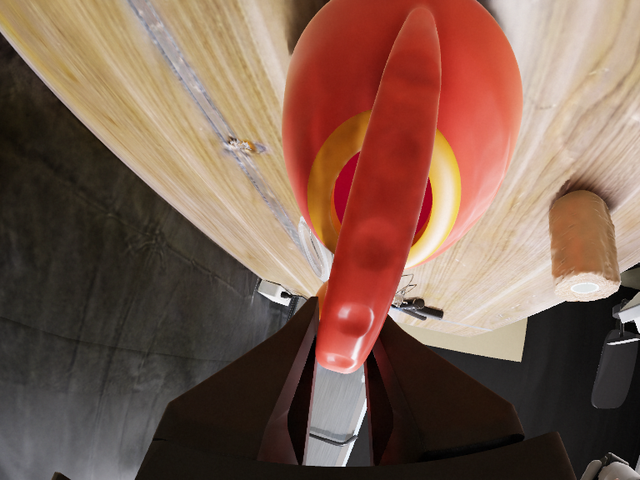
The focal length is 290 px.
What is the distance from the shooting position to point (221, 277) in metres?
0.733

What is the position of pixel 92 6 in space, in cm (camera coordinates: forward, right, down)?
(12.1, -17.5, -18.0)

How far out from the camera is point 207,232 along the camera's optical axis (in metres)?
0.613

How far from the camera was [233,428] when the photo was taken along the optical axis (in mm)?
37

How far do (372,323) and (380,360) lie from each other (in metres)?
0.016

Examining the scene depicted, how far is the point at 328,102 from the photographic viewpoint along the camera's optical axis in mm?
87

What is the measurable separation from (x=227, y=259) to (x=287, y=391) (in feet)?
2.405

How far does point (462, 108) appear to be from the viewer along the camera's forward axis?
75mm

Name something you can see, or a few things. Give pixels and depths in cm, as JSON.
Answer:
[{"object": "red watering can", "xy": [397, 137], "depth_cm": 5.2}, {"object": "black hand grip exerciser", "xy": [413, 309], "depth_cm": 60.4}, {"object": "white power outlet box", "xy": [279, 291], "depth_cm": 93.0}]

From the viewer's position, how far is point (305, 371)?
9.4 centimetres

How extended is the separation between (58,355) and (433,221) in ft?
1.813

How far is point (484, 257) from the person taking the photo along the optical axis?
1.054 feet

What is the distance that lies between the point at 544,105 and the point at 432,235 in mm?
118

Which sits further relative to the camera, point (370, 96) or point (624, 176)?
point (624, 176)

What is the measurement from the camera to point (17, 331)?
9.82 inches

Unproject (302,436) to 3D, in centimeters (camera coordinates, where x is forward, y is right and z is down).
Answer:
(7.8, -0.5, 6.3)

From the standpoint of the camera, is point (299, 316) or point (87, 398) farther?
point (87, 398)

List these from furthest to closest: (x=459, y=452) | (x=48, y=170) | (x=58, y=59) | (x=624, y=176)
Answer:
(x=48, y=170), (x=58, y=59), (x=624, y=176), (x=459, y=452)
